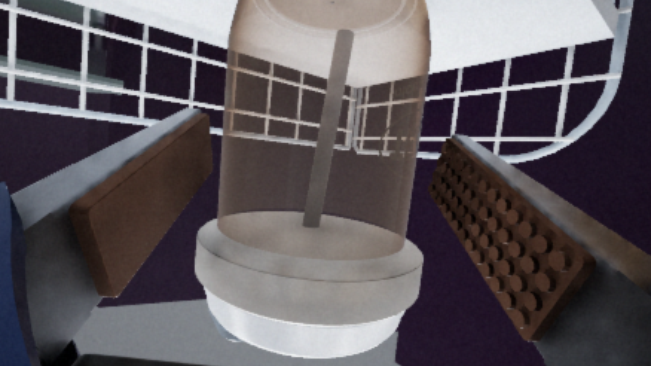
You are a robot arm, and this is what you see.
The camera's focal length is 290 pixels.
estimated 3D distance, the translucent brown cup @ x=330, y=240 to pixel x=614, y=85 (millimetres) = 136
3D distance between pixel x=43, y=296 and pixel x=578, y=128 (millimetres) = 180
distance from camera to pixel x=578, y=128 (millimetres) = 132
pixel x=552, y=24 camera depth (millimetres) = 115
real distance pixel x=228, y=256 to pixel x=523, y=52 (millimetres) = 161
proximity winner pixel x=43, y=296 vs the translucent brown cup @ x=330, y=240 = pixel x=43, y=296
